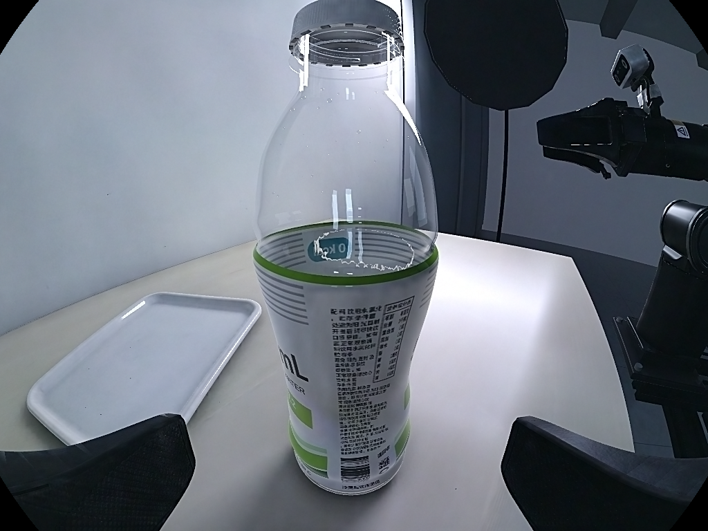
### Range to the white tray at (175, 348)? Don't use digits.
twenty-four centimetres

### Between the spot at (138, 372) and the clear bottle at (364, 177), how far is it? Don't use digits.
twenty-eight centimetres

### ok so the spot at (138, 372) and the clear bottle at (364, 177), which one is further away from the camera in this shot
the spot at (138, 372)

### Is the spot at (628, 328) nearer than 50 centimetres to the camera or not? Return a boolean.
true

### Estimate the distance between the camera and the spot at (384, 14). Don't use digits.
six centimetres

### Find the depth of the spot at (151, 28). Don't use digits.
twenty-nine centimetres

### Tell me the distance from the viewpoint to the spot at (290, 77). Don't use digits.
sixty-one centimetres

